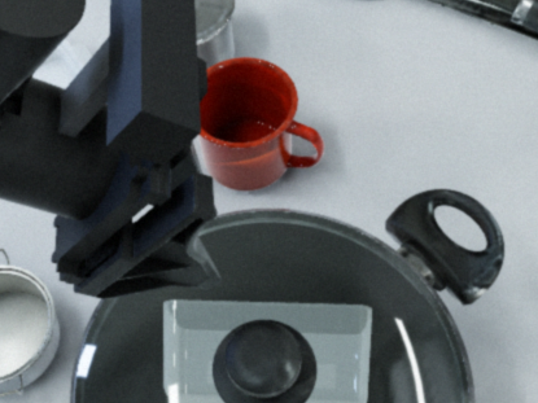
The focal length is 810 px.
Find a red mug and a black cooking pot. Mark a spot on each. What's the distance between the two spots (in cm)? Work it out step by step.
Red mug: pixel (244, 126), depth ≈ 74.1 cm
Black cooking pot: pixel (437, 259), depth ≈ 53.6 cm
Difference in the image plane ≈ 15.5 cm
Depth difference = 74.1 - 53.6 = 20.5 cm
Straight-line distance = √(difference in the image plane² + depth difference²) = √(15.5² + 20.5²) = 25.7 cm
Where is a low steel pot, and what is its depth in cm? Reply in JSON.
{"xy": [13, 314], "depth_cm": 66.8}
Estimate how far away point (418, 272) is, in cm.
52.4
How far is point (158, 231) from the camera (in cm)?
36.1
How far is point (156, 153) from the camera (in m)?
0.30
